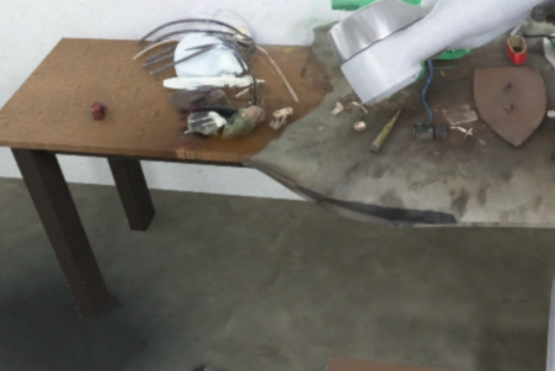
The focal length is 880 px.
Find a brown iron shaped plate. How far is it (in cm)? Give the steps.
Pixel: (522, 100)
Edges: (477, 107), (545, 107)
Span in the image = 545 − 477 = 68 px
Real span ≈ 13.2 cm
Distance from the camera = focal length × real span / span in the image = 880 × 13.2 / 68 = 170.8 cm
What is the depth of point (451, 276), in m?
2.14
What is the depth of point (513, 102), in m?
1.74
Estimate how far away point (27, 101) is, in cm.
187.9
